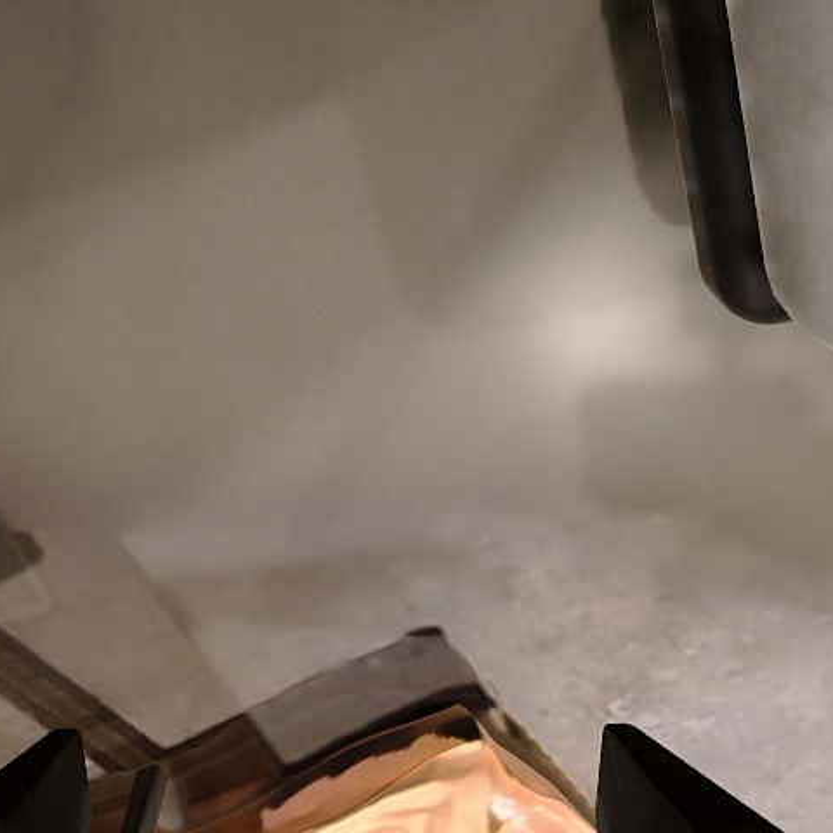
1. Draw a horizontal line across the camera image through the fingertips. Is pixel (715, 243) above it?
yes
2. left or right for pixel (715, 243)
right
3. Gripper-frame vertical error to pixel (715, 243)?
down 20 mm
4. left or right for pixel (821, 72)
right
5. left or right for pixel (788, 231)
right
